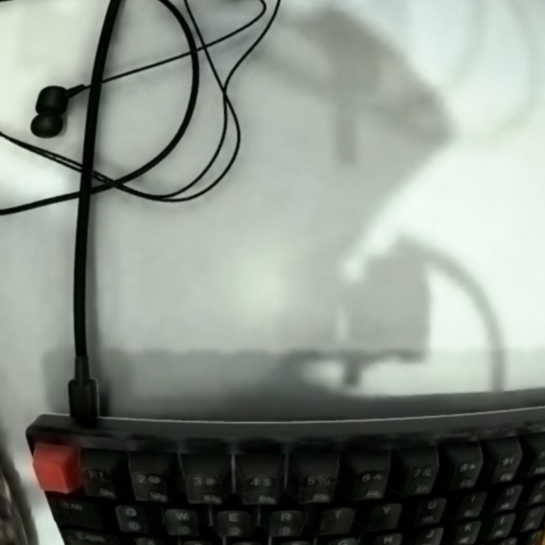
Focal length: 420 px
**Question:** What's the camera depth reading for pixel (107, 411)?
(a) 29 cm
(b) 100 cm
(c) 54 cm
(d) 16 cm
**Answer:** (d)

**Question:** What's the depth to the black keyboard cable at (86, 400)?
(a) 32 cm
(b) 21 cm
(c) 50 cm
(d) 14 cm
**Answer:** (d)

**Question:** Can you see whether pixel (0, 310) or pixel (266, 500) is farther from the camera?
(a) pixel (0, 310)
(b) pixel (266, 500)
**Answer:** (a)

**Question:** What distance is there between pixel (501, 449) and pixel (107, 411)?
(a) 5 cm
(b) 11 cm
(c) 7 cm
(d) 16 cm
**Answer:** (d)

